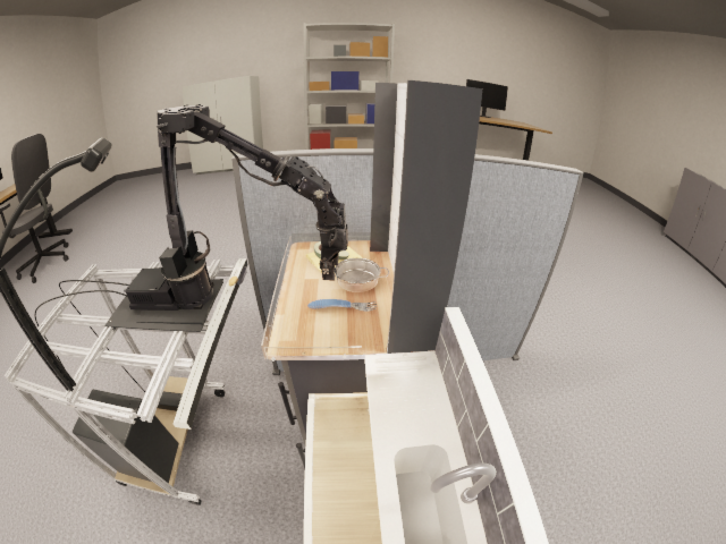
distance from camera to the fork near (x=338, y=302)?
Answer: 604mm.
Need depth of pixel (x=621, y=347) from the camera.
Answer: 1248mm.
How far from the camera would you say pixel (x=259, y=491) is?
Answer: 774mm.
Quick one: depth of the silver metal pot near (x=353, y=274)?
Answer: 707mm.
